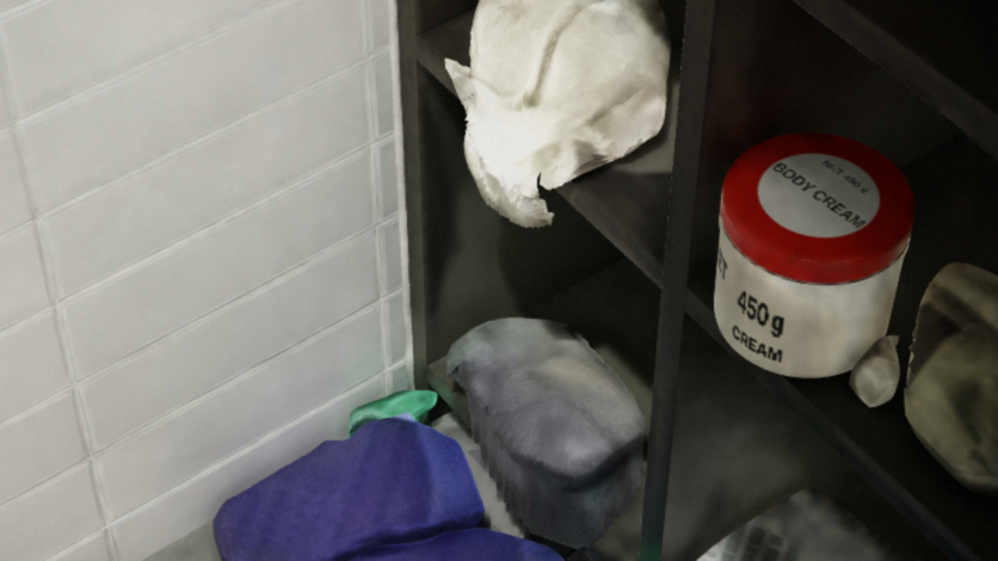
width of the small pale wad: 2 cm
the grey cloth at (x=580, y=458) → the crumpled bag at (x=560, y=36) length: 28 cm
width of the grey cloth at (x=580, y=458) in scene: 11 cm
